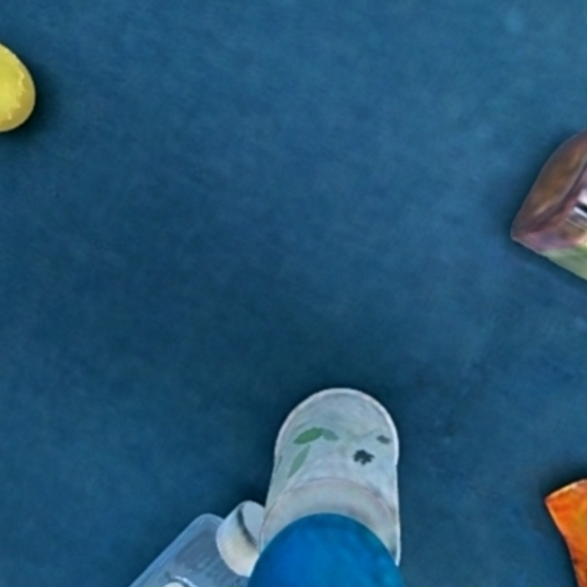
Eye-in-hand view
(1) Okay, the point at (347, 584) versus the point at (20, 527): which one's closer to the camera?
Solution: the point at (347, 584)
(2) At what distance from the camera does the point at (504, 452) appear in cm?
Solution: 21.6 centimetres
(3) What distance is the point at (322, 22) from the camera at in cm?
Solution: 22.0 centimetres
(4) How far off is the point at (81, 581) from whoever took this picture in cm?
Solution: 24.9 centimetres
